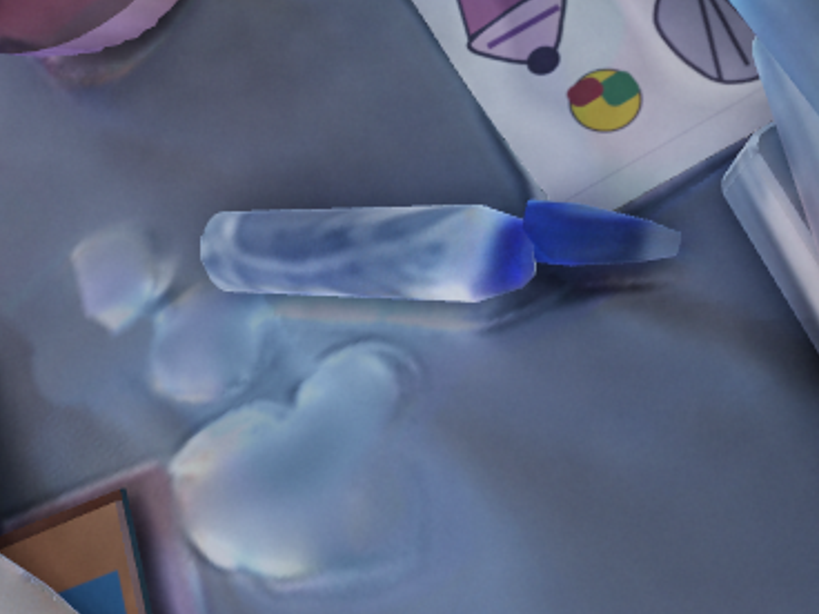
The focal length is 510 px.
approx. length of the clear bottle at [339, 241]: 0.101 m
the clear bottle at [339, 241] width: 0.026 m
